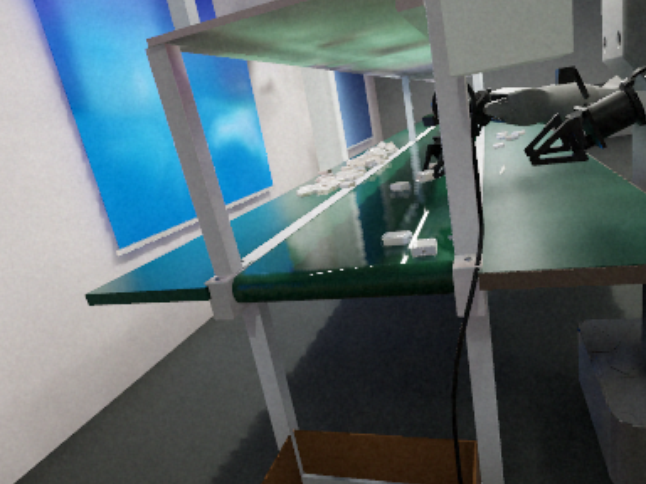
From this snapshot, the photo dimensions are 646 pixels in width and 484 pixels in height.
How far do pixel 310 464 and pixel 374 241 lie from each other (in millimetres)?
540

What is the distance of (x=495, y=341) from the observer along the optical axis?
1837 mm

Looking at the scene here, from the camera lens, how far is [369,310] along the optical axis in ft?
7.77

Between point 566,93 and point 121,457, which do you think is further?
point 121,457

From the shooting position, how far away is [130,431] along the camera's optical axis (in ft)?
5.66

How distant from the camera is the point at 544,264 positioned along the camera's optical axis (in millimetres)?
631

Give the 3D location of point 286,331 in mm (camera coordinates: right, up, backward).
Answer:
(-183, -460, -2305)

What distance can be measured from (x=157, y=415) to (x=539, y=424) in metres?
1.39

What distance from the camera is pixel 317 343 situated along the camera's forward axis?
83.45 inches

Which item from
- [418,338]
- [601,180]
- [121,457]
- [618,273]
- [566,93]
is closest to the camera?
[618,273]

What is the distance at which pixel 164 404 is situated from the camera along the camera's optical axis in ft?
6.12

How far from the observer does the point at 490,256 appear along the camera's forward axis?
2.304 ft

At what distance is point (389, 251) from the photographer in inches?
32.87

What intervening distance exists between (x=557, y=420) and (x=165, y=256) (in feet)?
4.03

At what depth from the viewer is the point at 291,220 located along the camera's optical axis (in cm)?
126.9

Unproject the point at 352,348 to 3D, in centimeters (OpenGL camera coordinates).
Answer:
(13.2, -47.7, -201.0)

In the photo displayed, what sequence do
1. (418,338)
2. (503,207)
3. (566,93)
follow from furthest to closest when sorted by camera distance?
(418,338) → (566,93) → (503,207)

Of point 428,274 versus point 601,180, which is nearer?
point 428,274

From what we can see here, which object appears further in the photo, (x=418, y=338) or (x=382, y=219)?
(x=418, y=338)

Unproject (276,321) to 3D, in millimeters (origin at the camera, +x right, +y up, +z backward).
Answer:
(-249, -434, -2451)

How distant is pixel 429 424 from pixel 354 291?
2.911ft

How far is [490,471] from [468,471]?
49mm

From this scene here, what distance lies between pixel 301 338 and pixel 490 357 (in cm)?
148.9
